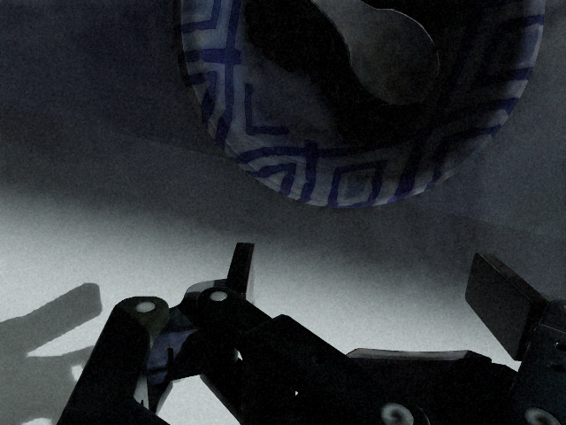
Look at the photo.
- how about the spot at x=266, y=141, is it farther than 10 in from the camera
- nope
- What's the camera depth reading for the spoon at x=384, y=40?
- 7.3 in
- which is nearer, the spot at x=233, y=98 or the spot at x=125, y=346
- the spot at x=125, y=346
